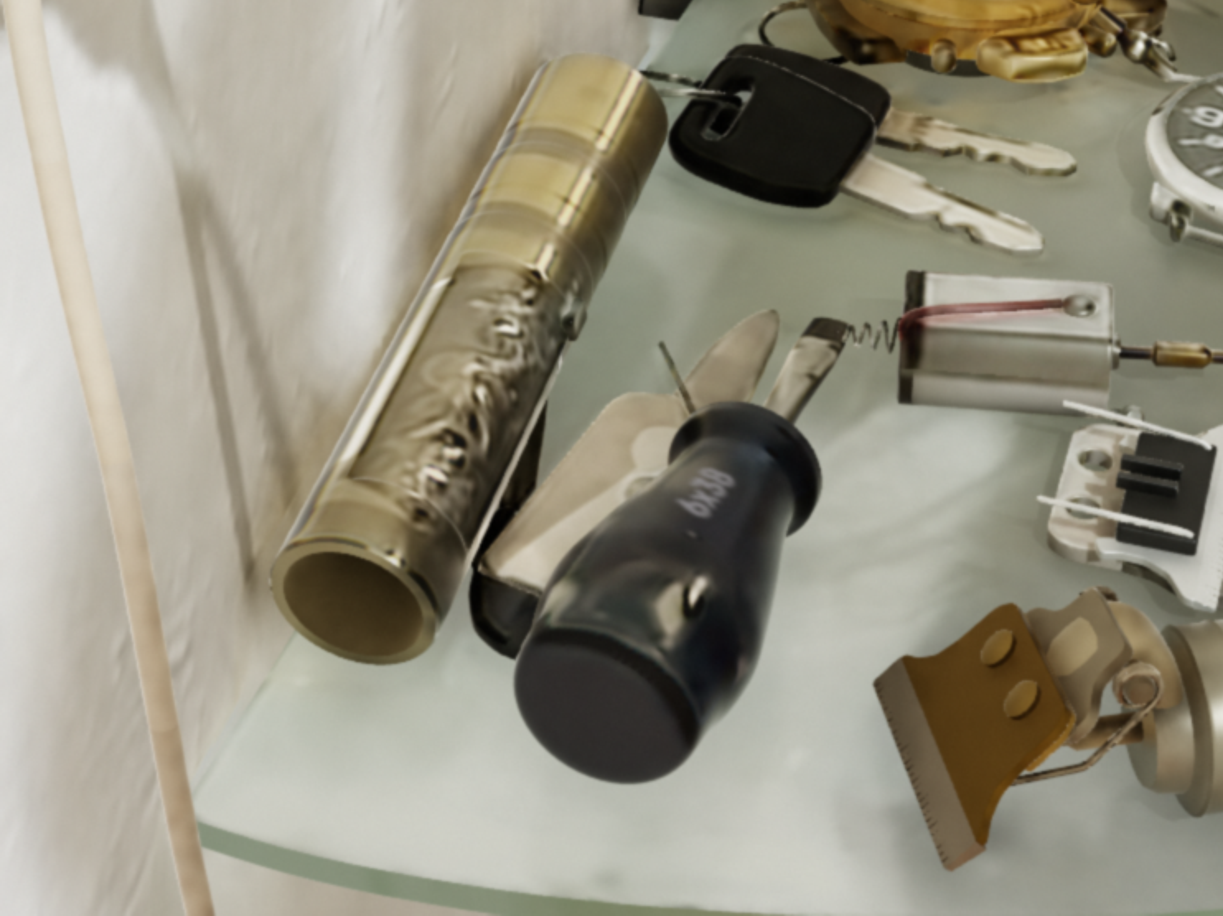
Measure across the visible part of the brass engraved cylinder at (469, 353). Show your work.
True size ≈ 2.2 cm
Opposite edges: (403, 321), (548, 393)
Size in pixels = √((548 - 403)² + (393 - 321)²) = 162 px
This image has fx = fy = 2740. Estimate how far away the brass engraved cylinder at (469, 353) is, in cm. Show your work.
Distance = focal length · true size / size in pixels = 2740 · 2.2 / 162 = 37.2 cm
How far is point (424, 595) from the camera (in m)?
0.34
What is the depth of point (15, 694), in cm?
28.8
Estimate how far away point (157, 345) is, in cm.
30.5
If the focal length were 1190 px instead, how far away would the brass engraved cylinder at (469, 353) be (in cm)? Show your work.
Distance = focal length · true size / size in pixels = 1190 · 2.2 / 162 = 16.2 cm
